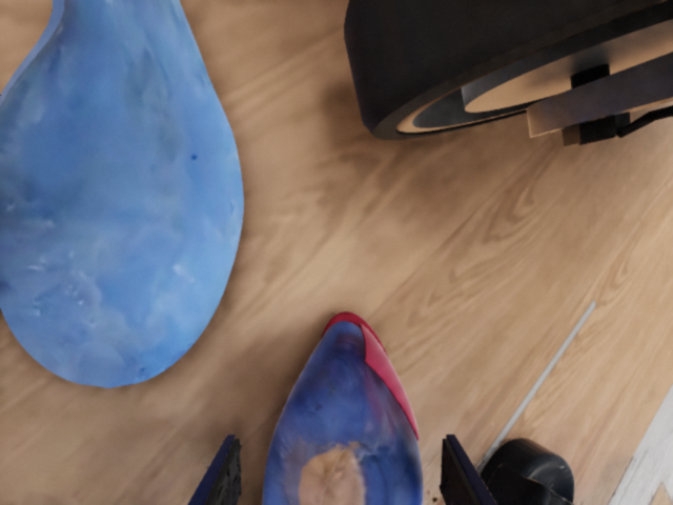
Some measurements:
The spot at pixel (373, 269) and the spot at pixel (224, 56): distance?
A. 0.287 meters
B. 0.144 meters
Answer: B. 0.144 meters
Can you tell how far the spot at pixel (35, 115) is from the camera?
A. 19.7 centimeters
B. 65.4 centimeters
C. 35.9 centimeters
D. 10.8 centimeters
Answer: D. 10.8 centimeters
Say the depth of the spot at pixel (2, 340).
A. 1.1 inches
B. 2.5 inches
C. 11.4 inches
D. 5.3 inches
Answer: D. 5.3 inches
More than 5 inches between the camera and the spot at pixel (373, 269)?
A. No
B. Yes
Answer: B. Yes
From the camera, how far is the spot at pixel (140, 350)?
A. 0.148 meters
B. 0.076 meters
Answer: A. 0.148 meters
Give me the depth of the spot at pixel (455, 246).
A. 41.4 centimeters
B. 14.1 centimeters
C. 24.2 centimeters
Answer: C. 24.2 centimeters
